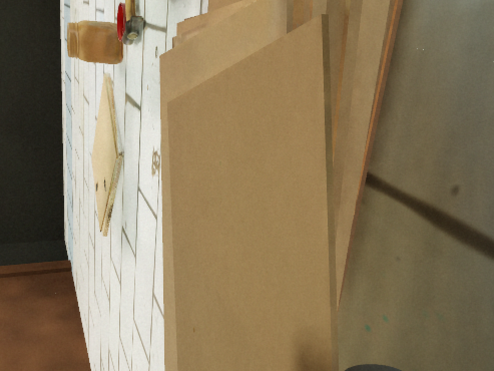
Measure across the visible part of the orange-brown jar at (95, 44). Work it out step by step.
Real size ≈ 7.1 cm
Edge pixels: (95, 21), (95, 63)
Apparent size = 63 − 21 = 42 px
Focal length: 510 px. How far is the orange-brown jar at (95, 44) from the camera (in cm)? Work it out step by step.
Distance from the camera = focal length × real size ÷ apparent size = 510 × 7.1 ÷ 42 = 86.2 cm
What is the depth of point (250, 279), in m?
0.255
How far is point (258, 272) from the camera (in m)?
0.246
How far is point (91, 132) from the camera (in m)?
1.404
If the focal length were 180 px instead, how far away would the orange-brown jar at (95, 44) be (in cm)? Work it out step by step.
Distance from the camera = focal length × real size ÷ apparent size = 180 × 7.1 ÷ 42 = 30.4 cm
